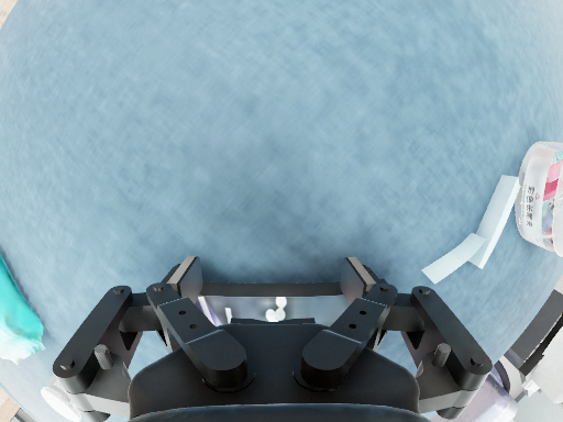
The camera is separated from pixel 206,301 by 5.5 inches.
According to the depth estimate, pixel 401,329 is 3.9 inches from the camera.
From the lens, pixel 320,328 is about 3.2 inches away.
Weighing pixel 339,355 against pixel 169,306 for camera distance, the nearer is pixel 339,355.
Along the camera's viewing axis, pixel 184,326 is 2.7 inches out.
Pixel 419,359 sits 3.1 inches from the camera.
